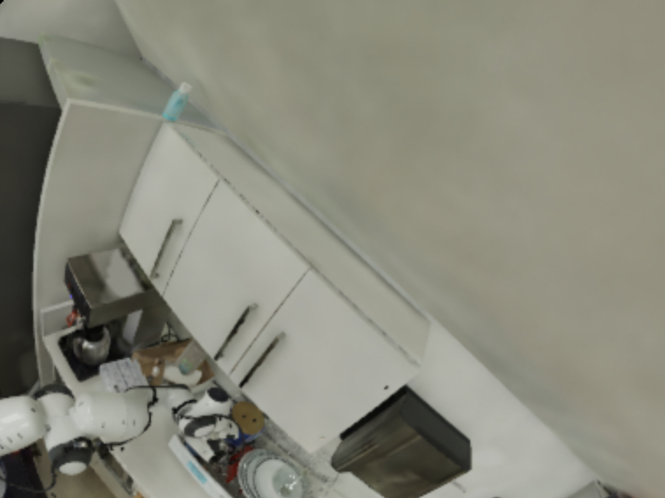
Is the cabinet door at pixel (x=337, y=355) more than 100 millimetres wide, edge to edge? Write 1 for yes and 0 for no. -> 1
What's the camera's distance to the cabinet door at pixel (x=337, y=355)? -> Approx. 722 millimetres
